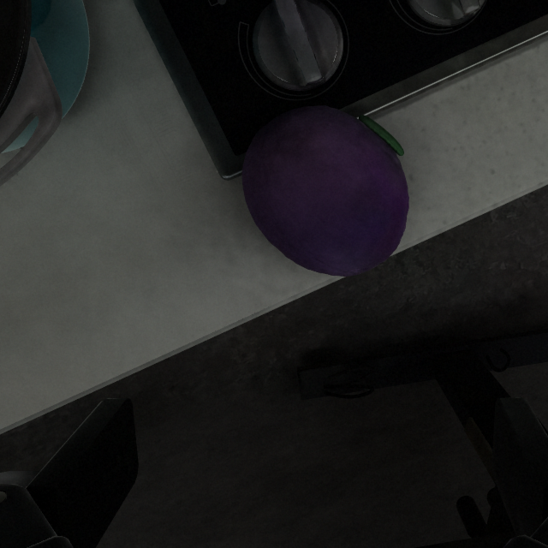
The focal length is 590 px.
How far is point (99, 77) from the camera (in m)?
0.279
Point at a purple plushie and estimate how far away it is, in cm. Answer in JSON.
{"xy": [327, 212], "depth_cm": 24.1}
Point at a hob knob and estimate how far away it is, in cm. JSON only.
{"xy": [296, 53], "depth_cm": 26.0}
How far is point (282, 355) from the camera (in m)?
1.241
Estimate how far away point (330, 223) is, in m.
0.242
